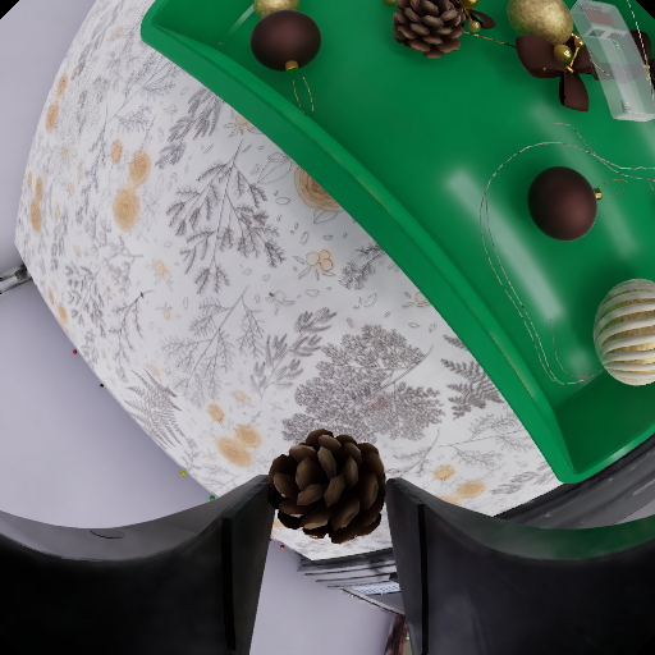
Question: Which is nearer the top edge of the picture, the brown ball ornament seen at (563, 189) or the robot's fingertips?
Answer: The brown ball ornament seen at (563, 189) is nearer the top of the picture than the robot's fingertips.

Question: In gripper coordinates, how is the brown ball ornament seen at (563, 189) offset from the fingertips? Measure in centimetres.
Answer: That's 10.8 cm right, 10.0 cm up and 5.5 cm forward.

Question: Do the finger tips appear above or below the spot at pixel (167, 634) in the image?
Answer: In the image, the finger tips are above the spot at pixel (167, 634).

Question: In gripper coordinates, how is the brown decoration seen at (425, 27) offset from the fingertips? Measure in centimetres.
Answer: That's 4.7 cm right, 17.8 cm up and 8.5 cm forward.

